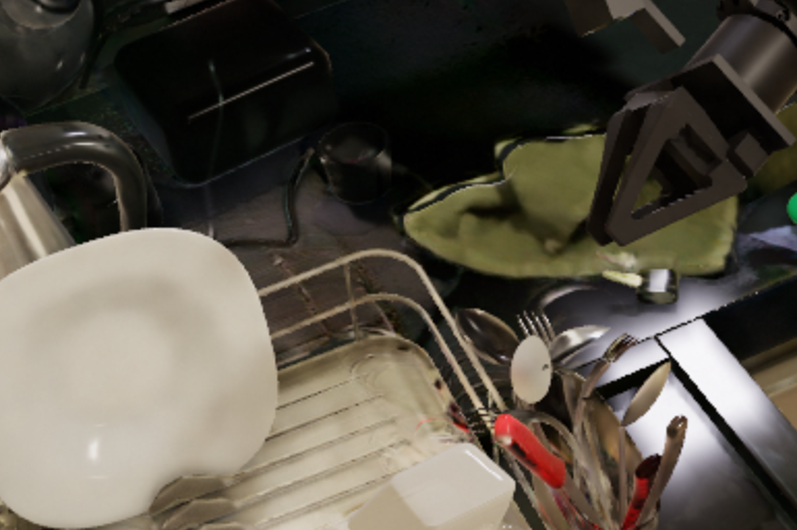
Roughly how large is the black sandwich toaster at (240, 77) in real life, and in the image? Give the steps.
Real span ~ 18.6 cm
Edge pixels: (136, 126), (317, 43)
Span in pixels = sqrt((317 - 136)**2 + (126 - 43)**2) = 199 px
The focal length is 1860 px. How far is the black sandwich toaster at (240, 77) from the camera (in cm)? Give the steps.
Distance = focal length * real span / span in pixels = 1860 * 18.6 / 199 = 173.8 cm
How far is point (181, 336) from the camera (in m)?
1.37
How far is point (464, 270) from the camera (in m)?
1.58
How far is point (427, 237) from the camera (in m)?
1.59
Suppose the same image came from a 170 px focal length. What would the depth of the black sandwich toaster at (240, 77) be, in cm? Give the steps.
Distance = focal length * real span / span in pixels = 170 * 18.6 / 199 = 15.9 cm
